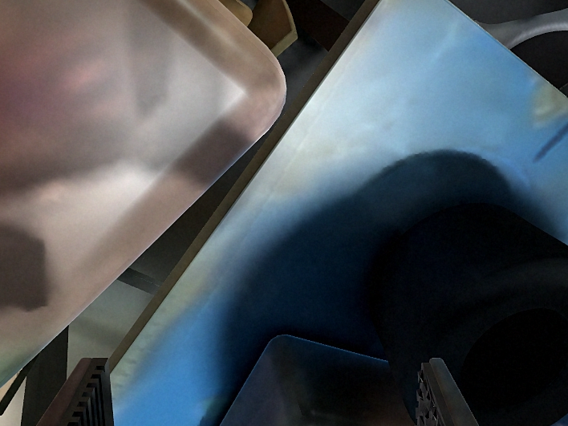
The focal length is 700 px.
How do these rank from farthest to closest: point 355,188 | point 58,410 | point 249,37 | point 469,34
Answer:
1. point 355,188
2. point 469,34
3. point 249,37
4. point 58,410

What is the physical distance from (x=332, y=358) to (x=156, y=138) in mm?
225

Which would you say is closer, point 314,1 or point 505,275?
point 505,275

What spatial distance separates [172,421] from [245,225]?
132 millimetres

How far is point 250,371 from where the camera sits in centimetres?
40.2

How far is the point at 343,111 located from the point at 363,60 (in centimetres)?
2.6

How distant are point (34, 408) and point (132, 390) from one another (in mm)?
254

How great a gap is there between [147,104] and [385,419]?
253 millimetres

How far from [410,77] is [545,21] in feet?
2.972

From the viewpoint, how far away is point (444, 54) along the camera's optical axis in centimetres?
34.1

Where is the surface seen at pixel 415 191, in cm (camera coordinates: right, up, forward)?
(7.0, 1.2, 37.4)

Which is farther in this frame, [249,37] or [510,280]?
[510,280]

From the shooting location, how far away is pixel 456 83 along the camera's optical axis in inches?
13.78

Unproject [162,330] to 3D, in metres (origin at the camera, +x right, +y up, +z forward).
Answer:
(-0.064, -0.062, 0.372)

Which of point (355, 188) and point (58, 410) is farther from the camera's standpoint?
point (355, 188)

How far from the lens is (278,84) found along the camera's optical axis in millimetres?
213

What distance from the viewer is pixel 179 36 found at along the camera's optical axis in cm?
19.2

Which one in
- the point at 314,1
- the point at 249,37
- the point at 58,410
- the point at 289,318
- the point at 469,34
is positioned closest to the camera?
the point at 58,410

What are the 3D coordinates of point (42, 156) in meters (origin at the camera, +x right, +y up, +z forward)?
(-0.066, 0.015, 0.193)

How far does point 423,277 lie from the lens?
33.9 cm

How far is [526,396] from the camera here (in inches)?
14.19

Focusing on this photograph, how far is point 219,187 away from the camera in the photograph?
44.06 inches

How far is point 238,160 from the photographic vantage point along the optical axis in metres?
1.107
